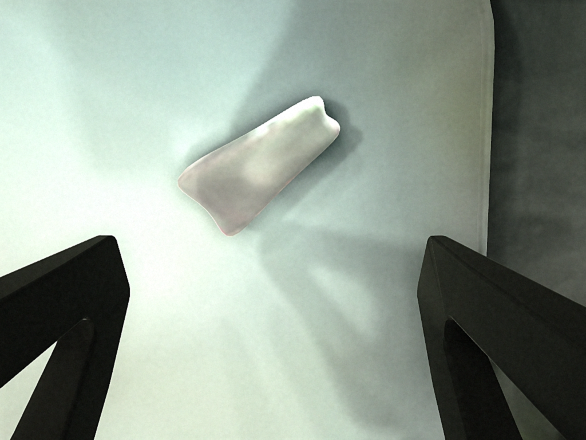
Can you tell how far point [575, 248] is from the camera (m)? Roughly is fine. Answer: 0.15m.
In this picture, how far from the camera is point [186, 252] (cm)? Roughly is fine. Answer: 12cm.
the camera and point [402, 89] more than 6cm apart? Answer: Yes.
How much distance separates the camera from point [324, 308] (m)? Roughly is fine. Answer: 0.13m.
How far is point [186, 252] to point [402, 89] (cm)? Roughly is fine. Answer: 7cm.
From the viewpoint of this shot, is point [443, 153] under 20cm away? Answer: Yes.
